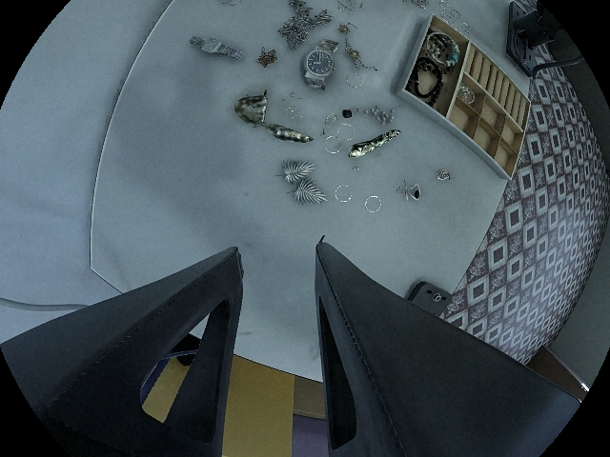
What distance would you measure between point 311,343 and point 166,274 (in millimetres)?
241

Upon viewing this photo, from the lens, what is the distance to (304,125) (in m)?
0.236

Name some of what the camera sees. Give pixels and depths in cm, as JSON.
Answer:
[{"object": "thick silver jewelry", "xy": [301, 9], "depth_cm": 19.0}, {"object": "silver bracelet watch", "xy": [234, 53], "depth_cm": 20.2}, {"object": "palm leaf earring", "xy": [302, 168], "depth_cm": 24.5}, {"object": "white jewelry tray", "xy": [501, 143], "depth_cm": 22.1}]

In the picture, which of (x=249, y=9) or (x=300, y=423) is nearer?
(x=249, y=9)

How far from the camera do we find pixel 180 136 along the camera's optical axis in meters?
0.236

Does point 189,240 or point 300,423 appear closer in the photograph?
point 189,240

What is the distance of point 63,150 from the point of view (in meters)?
0.166

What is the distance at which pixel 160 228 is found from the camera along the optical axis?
0.266m

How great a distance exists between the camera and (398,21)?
0.194 m

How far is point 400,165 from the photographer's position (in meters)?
0.247

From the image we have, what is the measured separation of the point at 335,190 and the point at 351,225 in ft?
0.150

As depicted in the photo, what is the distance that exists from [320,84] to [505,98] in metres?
0.280

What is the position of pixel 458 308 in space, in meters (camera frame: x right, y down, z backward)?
(1.016, 0.532, -1.182)

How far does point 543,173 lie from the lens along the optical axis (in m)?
0.940

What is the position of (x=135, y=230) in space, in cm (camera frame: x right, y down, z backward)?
(-24.9, 0.4, -26.7)

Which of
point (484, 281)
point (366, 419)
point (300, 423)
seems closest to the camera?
point (366, 419)

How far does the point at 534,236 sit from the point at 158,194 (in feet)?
6.805

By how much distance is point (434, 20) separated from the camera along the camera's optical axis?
176mm
